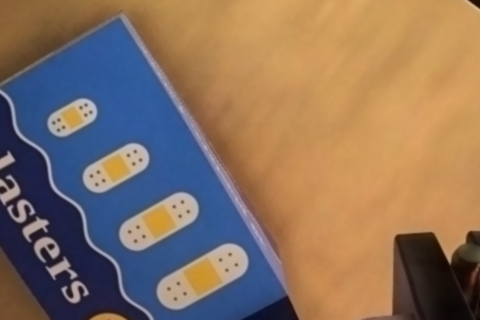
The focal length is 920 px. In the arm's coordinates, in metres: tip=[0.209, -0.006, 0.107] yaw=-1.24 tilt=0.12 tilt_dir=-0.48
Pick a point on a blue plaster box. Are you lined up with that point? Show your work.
Blue plaster box: pixel (79, 220)
Going straight down, the gripper lands at: (317, 102)
Gap right in the picture ~ -0.082 m
Gap up in the picture ~ -0.029 m
Picture right, in the arm's axes = (cos(yaw), sin(yaw)) = (cos(-1.24), sin(-1.24)) = (0.325, -0.946)
Picture up, in the arm's axes = (-sin(yaw), cos(yaw)) = (0.946, 0.325)
Move = gap right * picture right + gap up * picture up = -0.082 * (0.325, -0.946) + (-0.029) * (0.946, 0.325) = (-0.054, 0.068) m
New position = tip + move = (0.209, -0.006) + (-0.054, 0.068) = (0.155, 0.062) m
Distance to move = sqrt((-0.054)**2 + 0.068**2) = 0.087 m
Lined up (within 0.02 m)? 0.087 >= 0.02, so no
